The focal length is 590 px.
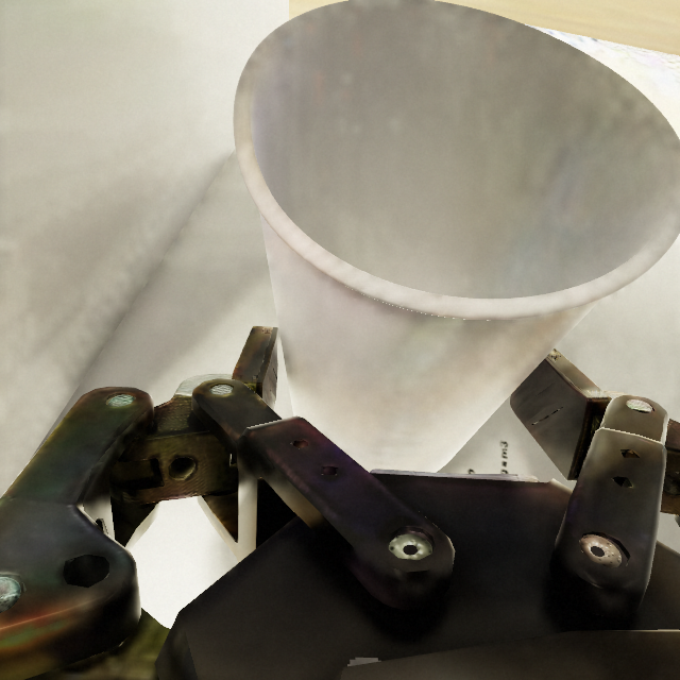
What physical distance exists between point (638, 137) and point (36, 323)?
0.540 ft

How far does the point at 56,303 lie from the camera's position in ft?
0.601

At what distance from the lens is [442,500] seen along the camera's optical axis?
3.73 inches

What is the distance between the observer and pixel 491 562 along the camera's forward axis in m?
0.082

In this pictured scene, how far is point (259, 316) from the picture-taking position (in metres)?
0.231

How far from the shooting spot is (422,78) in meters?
0.148

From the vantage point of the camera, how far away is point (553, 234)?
0.489 feet

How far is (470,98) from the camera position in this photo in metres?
0.148

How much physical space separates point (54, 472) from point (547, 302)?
78mm

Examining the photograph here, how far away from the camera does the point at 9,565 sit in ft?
0.240

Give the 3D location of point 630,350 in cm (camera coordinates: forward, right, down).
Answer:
(23.2, 11.4, 0.4)

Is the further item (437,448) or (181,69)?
(181,69)

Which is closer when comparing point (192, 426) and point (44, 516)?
point (44, 516)

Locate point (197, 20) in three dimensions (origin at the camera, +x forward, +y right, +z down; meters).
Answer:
(0.218, -0.053, -0.118)

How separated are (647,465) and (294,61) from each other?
10.8 centimetres

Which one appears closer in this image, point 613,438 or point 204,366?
point 613,438
